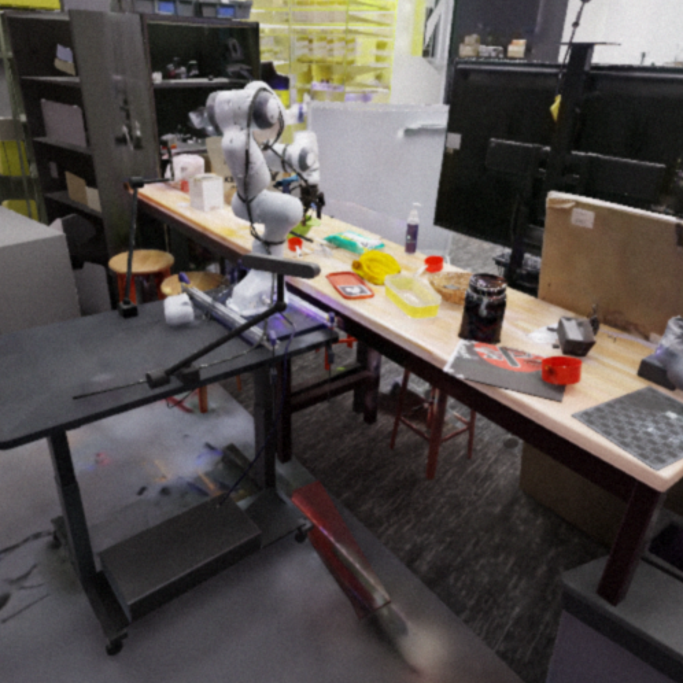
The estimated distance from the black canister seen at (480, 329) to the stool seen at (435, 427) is 3 ft.
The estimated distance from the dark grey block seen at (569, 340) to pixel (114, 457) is 7 ft.
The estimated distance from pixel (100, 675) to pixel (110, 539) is 2 ft.
